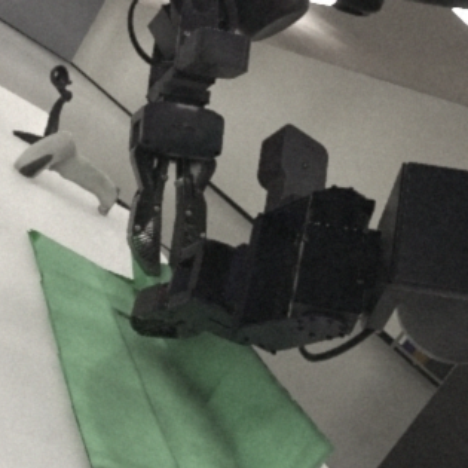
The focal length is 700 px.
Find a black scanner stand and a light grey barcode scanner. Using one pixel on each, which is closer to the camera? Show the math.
Black scanner stand: at (64, 79), depth ≈ 158.8 cm
Light grey barcode scanner: at (73, 170), depth ≈ 109.5 cm
Compare the depths: 109.5 < 158.8
Closer to the camera: light grey barcode scanner
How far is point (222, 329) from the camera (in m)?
0.553
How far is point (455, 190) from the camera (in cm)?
39.5
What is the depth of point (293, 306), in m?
0.439
